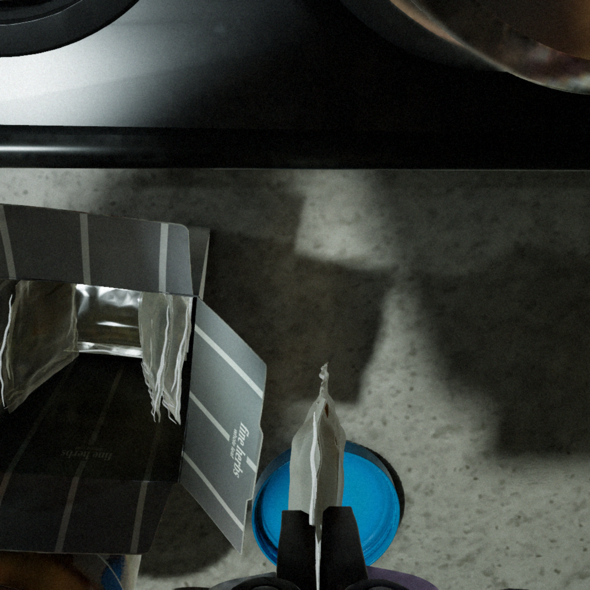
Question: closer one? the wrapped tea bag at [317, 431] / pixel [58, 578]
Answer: wrapped tea bag at [317, 431]

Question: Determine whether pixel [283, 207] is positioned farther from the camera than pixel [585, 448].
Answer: no

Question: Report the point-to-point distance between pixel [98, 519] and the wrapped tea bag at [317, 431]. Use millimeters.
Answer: 180

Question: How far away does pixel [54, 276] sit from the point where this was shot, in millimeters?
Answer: 272

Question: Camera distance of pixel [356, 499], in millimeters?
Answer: 461

